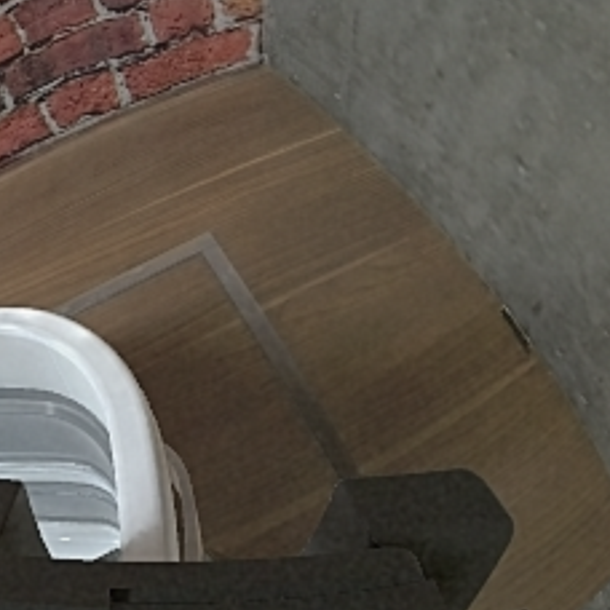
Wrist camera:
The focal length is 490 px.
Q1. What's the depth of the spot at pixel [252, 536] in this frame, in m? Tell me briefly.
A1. About 0.355 m from the camera.

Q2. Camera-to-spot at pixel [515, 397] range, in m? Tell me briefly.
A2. It's about 0.432 m away.

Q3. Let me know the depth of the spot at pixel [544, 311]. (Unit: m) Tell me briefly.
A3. It's 0.429 m away.

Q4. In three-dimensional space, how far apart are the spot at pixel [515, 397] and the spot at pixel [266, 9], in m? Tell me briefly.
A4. Somewhere around 0.544 m.

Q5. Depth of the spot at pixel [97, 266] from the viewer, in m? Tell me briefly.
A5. Roughly 0.467 m.

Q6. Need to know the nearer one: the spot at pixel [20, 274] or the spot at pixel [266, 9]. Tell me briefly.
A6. The spot at pixel [20, 274], it seems.

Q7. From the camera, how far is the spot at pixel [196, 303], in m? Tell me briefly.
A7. I'd say 0.453 m.

